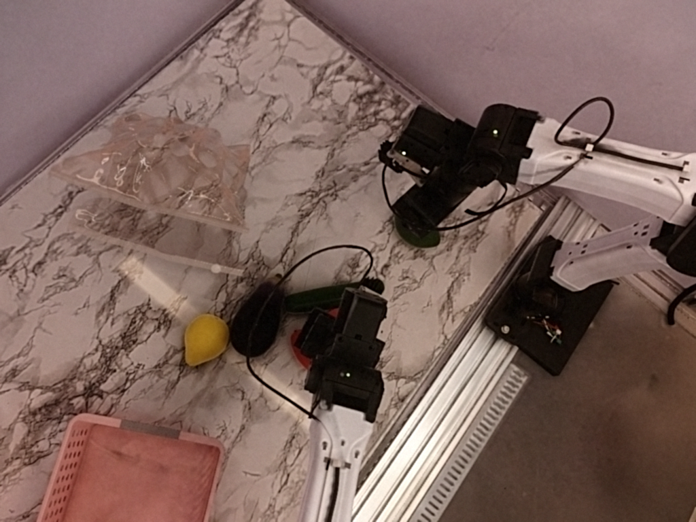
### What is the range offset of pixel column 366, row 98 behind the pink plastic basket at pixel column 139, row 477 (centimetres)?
Estimated 23.8 cm.

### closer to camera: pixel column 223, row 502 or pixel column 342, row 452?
Pixel column 342, row 452.

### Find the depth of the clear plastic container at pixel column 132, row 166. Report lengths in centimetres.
The clear plastic container at pixel column 132, row 166 sits about 71.0 cm away.

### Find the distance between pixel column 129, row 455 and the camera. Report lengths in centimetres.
Around 77.6 cm.

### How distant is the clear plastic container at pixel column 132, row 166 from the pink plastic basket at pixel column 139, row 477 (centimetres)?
I get 44.9 cm.

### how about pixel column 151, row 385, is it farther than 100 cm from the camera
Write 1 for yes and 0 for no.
0

